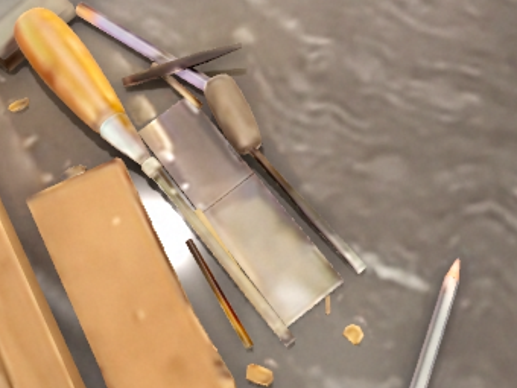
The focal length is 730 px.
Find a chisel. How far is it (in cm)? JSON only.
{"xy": [73, 85], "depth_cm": 41.1}
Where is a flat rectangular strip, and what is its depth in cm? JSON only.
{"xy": [294, 282], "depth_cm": 39.2}
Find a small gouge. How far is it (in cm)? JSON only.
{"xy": [234, 127], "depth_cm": 41.1}
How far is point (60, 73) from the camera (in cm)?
41.4
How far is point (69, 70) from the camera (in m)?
0.413
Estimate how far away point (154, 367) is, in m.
0.354
